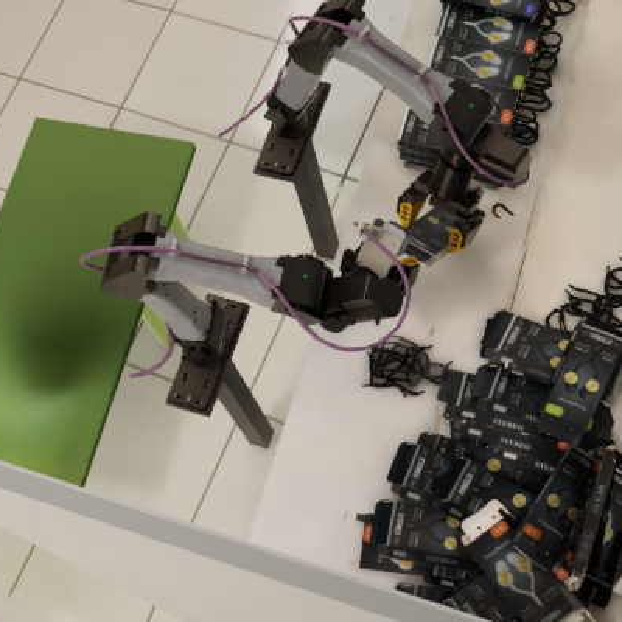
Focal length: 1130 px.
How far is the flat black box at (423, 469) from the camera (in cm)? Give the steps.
Actual size ≈ 8.7 cm
Edge pixels: (412, 501), (431, 449)
Apparent size = √((431 - 412)² + (501 - 449)²) = 55 px
Distance from the camera = focal length × actual size / apparent size = 1130 × 8.7 / 55 = 178.7 cm
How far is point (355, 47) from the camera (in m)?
1.618
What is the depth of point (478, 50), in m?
1.952
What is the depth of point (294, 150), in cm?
204.7
